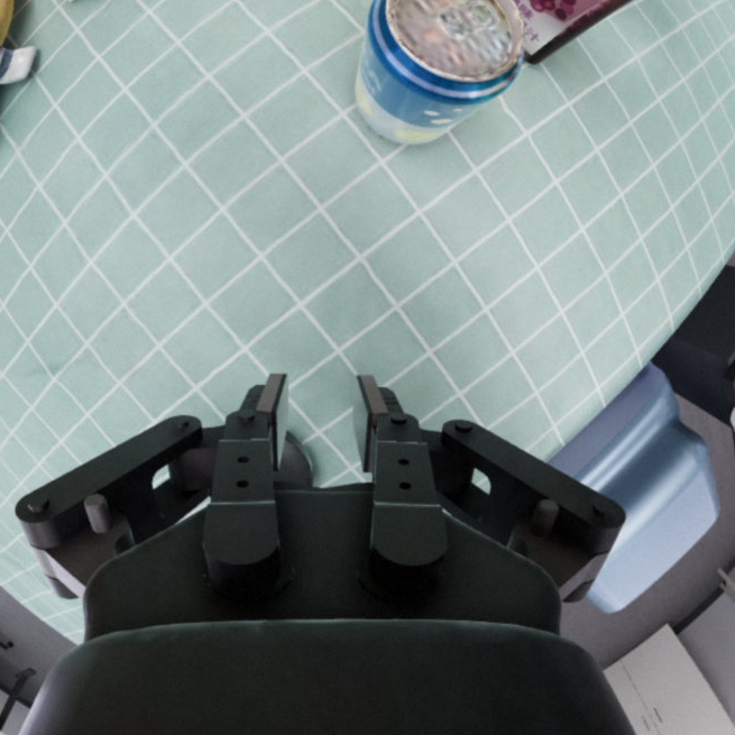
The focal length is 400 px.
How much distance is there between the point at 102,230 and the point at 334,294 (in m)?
0.163

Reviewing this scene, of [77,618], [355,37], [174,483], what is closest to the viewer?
[174,483]

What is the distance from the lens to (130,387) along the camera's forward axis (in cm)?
25.5

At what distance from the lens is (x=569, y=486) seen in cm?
8.5

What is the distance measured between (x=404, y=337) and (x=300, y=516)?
195 mm

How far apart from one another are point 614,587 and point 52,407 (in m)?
0.620

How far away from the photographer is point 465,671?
23 mm

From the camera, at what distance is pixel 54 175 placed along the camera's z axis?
194 millimetres

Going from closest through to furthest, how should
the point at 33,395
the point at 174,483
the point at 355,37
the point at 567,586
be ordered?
the point at 567,586, the point at 174,483, the point at 355,37, the point at 33,395

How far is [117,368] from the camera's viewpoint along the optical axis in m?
0.247

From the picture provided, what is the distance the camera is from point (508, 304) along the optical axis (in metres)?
0.260

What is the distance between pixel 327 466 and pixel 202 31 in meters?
0.315

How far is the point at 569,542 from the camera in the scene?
77mm

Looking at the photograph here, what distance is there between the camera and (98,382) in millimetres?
250

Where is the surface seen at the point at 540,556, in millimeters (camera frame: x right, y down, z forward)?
(37, 40, 74)

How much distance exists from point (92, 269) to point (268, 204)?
5.17 inches

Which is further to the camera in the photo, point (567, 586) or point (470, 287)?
point (470, 287)

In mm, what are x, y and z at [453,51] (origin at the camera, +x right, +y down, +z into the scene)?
(35, -113, 112)

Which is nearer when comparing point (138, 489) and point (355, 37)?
point (138, 489)

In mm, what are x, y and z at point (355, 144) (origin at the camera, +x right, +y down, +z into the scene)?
(-5, -133, 214)

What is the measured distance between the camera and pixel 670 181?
9.37 inches

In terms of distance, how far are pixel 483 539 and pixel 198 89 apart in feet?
0.875

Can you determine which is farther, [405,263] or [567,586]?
[405,263]
